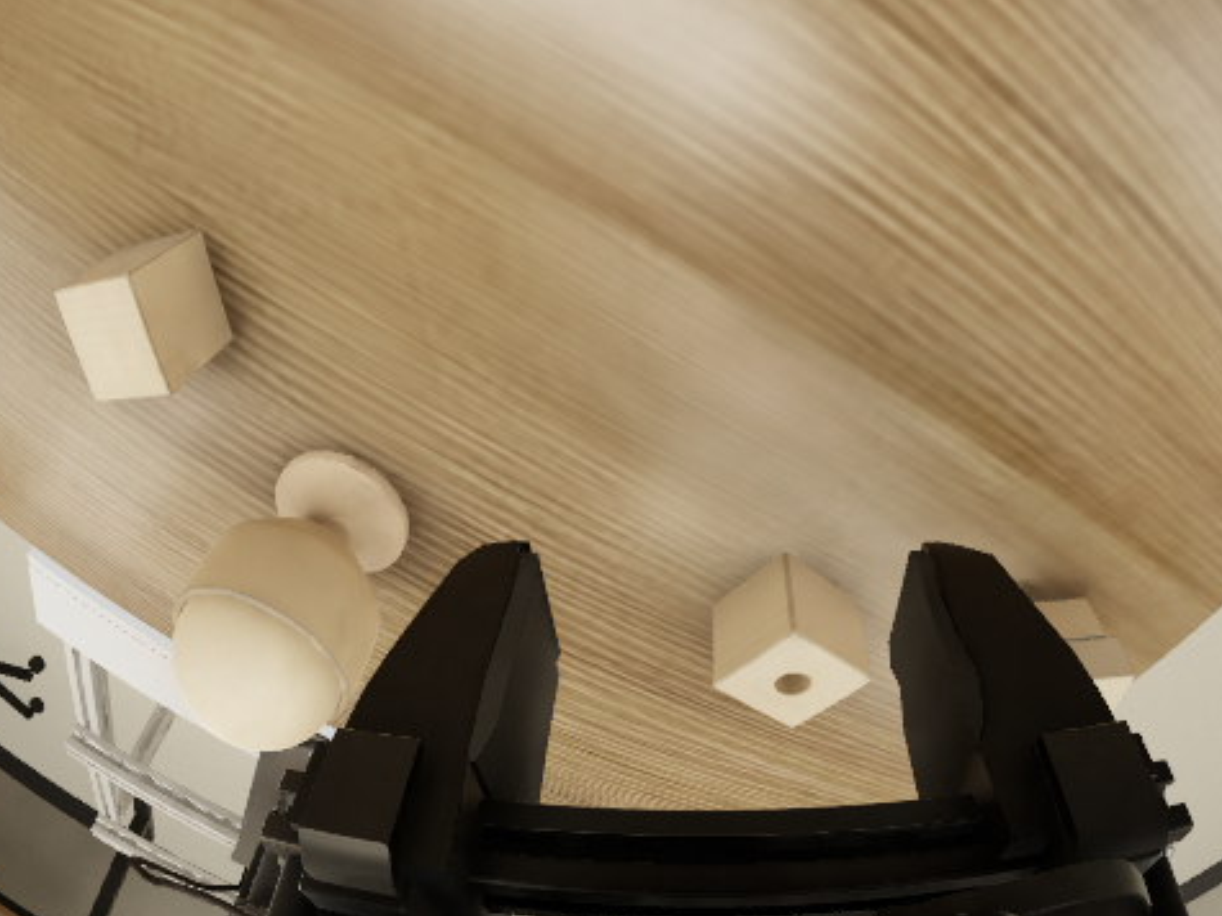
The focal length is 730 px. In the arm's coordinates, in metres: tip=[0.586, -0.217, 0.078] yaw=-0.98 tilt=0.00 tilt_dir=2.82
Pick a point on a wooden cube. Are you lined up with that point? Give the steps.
Wooden cube: pixel (160, 304)
Where the gripper would land: (720, 362)
Error right in the picture ≈ -0.125 m
Error up in the picture ≈ 0.027 m
Picture right, in the arm's axes = (cos(yaw), sin(yaw)) = (cos(-0.98), sin(-0.98)) = (0.557, -0.830)
Picture up, in the arm's axes = (-sin(yaw), cos(yaw)) = (0.830, 0.557)
Move = error right * picture right + error up * picture up = -0.125 * (0.557, -0.830) + 0.027 * (0.830, 0.557) = (-0.047, 0.119) m
Target = tip + move = (0.586, -0.217) + (-0.047, 0.119) = (0.539, -0.098) m
Distance to move = sqrt((-0.047)^2 + 0.119^2) = 0.128 m
Lined up (within 0.02 m)? 0.128 >= 0.02, so no
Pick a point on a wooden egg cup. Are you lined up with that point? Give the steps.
Wooden egg cup: pixel (266, 564)
Where the gripper would land: (720, 362)
Error right in the picture ≈ -0.097 m
Error up in the picture ≈ -0.023 m
Picture right, in the arm's axes = (cos(yaw), sin(yaw)) = (cos(-0.98), sin(-0.98)) = (0.557, -0.830)
Picture up, in the arm's axes = (-sin(yaw), cos(yaw)) = (0.830, 0.557)
Move = error right * picture right + error up * picture up = -0.097 * (0.557, -0.830) + (-0.023) * (0.830, 0.557) = (-0.073, 0.068) m
Target = tip + move = (0.586, -0.217) + (-0.073, 0.068) = (0.513, -0.149) m
Distance to move = sqrt((-0.073)^2 + 0.068^2) = 0.100 m
Lined up (within 0.02 m)? 0.100 >= 0.02, so no
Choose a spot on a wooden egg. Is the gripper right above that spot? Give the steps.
Wooden egg: pixel (253, 649)
Where the gripper would land: (720, 362)
Error right in the picture ≈ -0.094 m
Error up in the picture ≈ -0.030 m
Picture right, in the arm's axes = (cos(yaw), sin(yaw)) = (cos(-0.98), sin(-0.98)) = (0.557, -0.830)
Picture up, in the arm's axes = (-sin(yaw), cos(yaw)) = (0.830, 0.557)
Move = error right * picture right + error up * picture up = -0.094 * (0.557, -0.830) + (-0.030) * (0.830, 0.557) = (-0.077, 0.061) m
Target = tip + move = (0.586, -0.217) + (-0.077, 0.061) = (0.509, -0.156) m
Distance to move = sqrt((-0.077)^2 + 0.061^2) = 0.098 m
Lined up (within 0.02 m)? 0.098 >= 0.02, so no
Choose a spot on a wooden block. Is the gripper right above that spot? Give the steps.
Wooden block: pixel (778, 639)
Where the gripper would land: (720, 362)
Error right in the picture ≈ 0.015 m
Error up in the picture ≈ -0.061 m
Picture right, in the arm's axes = (cos(yaw), sin(yaw)) = (cos(-0.98), sin(-0.98)) = (0.557, -0.830)
Picture up, in the arm's axes = (-sin(yaw), cos(yaw)) = (0.830, 0.557)
Move = error right * picture right + error up * picture up = 0.015 * (0.557, -0.830) + (-0.061) * (0.830, 0.557) = (-0.042, -0.046) m
Target = tip + move = (0.586, -0.217) + (-0.042, -0.046) = (0.544, -0.263) m
Distance to move = sqrt((-0.042)^2 + (-0.046)^2) = 0.062 m
Lined up (within 0.02 m)? 0.062 >= 0.02, so no
